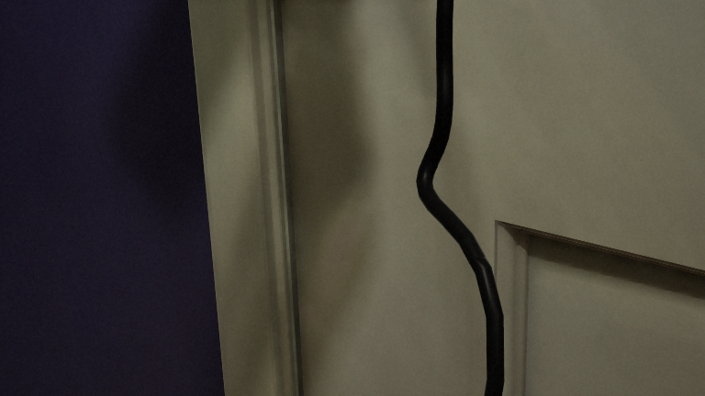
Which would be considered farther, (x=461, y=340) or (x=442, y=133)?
(x=461, y=340)

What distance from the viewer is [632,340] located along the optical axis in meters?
1.016

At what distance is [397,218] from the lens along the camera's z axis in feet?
3.367

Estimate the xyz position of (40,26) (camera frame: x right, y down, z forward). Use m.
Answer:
(-0.184, -0.102, 1.076)

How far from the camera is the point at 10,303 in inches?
47.89

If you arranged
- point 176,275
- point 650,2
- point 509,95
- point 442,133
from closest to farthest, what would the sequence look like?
point 442,133 → point 650,2 → point 509,95 → point 176,275

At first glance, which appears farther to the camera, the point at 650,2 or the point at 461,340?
the point at 461,340

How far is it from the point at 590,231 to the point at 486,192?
61 mm

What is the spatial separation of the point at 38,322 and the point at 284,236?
0.234 meters

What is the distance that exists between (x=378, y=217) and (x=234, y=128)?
96mm

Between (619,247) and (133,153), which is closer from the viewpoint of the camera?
(619,247)

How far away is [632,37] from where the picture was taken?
899 millimetres

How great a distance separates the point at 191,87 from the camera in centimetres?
104.7

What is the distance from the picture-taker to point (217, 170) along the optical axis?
3.421ft

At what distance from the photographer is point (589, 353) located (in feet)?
3.393

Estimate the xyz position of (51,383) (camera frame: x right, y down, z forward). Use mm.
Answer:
(-204, 126, 1239)

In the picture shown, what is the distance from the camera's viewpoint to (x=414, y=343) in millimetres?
1069

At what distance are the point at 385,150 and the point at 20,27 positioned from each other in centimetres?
24.1

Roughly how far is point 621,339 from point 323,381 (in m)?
0.199

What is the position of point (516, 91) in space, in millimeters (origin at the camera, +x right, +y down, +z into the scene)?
(85, -56, 946)

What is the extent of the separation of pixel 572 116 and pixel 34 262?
0.412 meters

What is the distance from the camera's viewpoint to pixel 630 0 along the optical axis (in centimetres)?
88.9

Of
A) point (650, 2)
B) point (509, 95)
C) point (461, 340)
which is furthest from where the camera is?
point (461, 340)
